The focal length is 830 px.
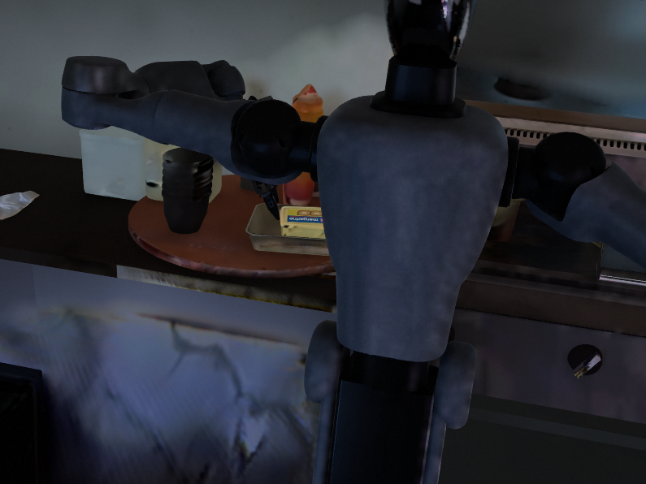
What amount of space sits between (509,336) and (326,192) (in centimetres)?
49.9

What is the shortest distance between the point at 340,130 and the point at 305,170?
14.1cm

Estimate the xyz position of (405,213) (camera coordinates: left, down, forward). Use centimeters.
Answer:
(-11.5, -3.9, 115.7)

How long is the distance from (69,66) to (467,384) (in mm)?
824

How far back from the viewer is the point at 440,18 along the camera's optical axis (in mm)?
1104

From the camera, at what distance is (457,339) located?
1.52 meters

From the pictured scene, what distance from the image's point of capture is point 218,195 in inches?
81.66

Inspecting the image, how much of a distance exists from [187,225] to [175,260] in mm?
118

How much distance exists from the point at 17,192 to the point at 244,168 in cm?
96.7

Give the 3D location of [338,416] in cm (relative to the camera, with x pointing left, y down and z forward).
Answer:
(-2.5, 28.6, 136.8)

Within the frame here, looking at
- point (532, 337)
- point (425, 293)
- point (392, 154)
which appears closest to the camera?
point (392, 154)

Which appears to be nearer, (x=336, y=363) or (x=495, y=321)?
(x=336, y=363)

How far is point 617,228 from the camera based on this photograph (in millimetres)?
1128

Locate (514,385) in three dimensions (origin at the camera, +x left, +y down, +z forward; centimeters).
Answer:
(-35.0, 26.2, 152.9)

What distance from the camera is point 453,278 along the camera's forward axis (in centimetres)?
120.7

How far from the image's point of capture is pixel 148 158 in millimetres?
1966

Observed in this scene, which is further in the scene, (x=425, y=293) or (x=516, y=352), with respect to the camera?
(x=516, y=352)

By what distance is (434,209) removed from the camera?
3.761 feet

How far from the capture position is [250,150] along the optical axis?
1.25 metres

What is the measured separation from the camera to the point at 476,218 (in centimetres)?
116.5

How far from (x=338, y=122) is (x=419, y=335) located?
1.123 ft

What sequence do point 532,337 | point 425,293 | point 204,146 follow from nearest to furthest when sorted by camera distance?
point 425,293
point 204,146
point 532,337

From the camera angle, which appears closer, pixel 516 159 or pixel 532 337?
pixel 516 159
